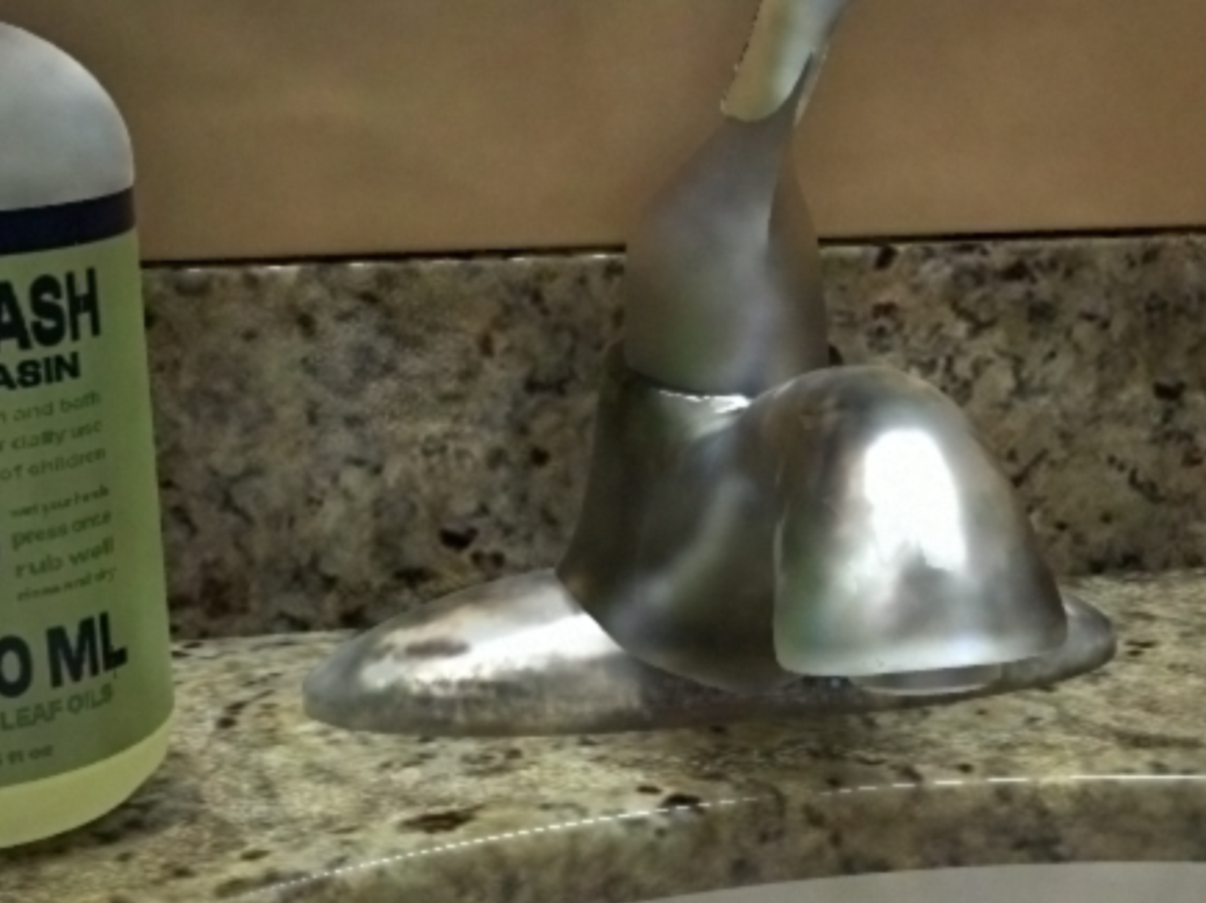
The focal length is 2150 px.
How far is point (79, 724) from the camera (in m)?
0.341
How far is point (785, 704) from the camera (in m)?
0.405
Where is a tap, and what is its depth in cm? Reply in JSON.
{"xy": [702, 574], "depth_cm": 36.8}
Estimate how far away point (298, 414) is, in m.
0.441
